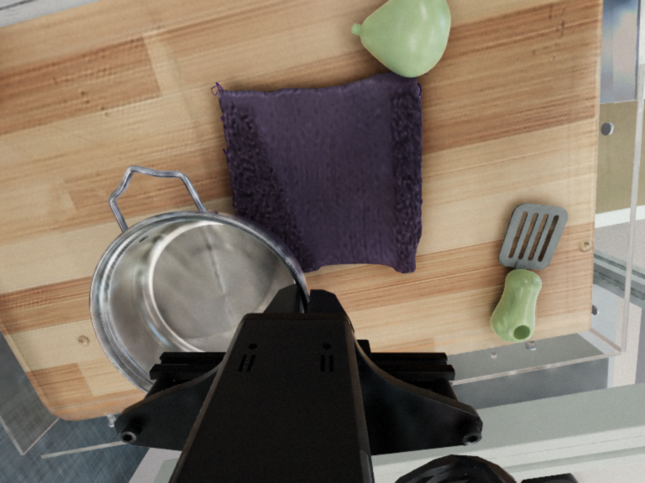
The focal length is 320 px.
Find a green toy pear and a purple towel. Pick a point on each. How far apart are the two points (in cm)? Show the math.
Green toy pear: at (422, 31), depth ≈ 13.3 cm
Purple towel: at (322, 173), depth ≈ 17.2 cm
Difference in the image plane ≈ 6.6 cm
Depth difference = 17.2 − 13.3 = 3.9 cm
Distance = √(difference in the image plane² + depth difference²) = √(6.6² + 3.9²) = 7.7 cm
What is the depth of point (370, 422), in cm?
8.8
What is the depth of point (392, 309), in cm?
20.9
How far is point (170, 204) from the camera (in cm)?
19.0
